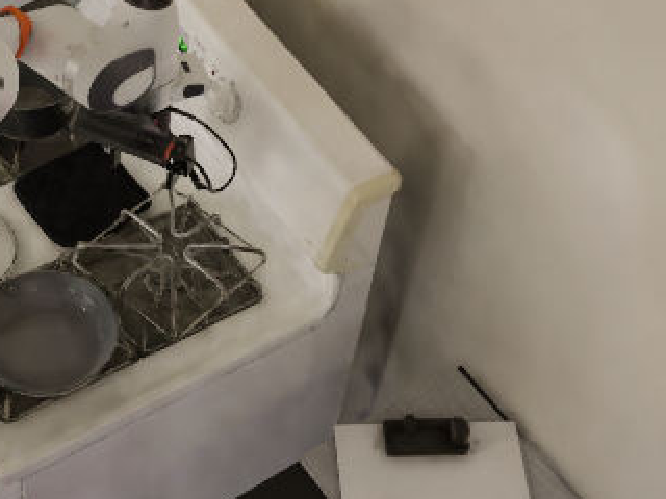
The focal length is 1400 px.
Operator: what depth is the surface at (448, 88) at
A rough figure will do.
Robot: Depth: 2.0 meters.
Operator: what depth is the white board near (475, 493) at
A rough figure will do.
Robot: Depth: 2.2 meters.
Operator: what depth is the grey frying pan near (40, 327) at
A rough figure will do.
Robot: Depth: 2.0 meters.
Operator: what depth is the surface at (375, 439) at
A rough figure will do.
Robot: Depth: 2.2 meters.
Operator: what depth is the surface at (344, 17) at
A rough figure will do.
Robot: Depth: 2.2 meters.
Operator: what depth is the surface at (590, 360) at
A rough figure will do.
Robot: Depth: 2.0 meters.
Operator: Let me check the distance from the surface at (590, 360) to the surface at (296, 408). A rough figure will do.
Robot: Approximately 0.6 meters.
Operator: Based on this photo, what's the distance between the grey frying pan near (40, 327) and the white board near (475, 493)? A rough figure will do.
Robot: Somewhere around 0.7 meters.
